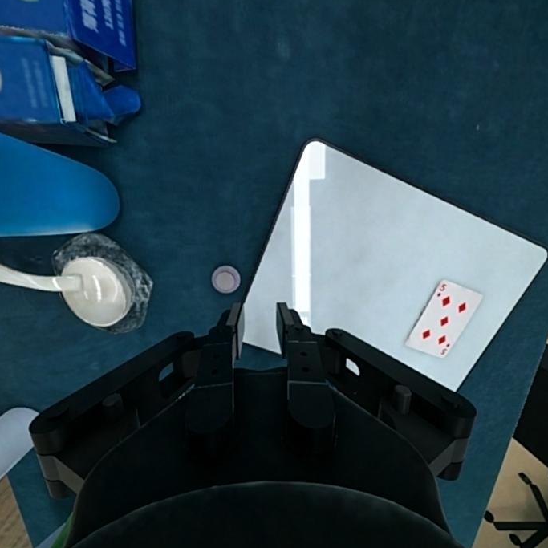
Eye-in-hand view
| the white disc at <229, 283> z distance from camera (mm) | 227 |
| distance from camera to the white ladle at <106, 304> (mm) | 223 |
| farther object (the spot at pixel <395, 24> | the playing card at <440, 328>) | playing card at <440, 328> |
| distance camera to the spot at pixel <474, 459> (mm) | 330 |
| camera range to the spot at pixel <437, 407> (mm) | 67 |
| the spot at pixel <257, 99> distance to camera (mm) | 200 |
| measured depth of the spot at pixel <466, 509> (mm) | 356 |
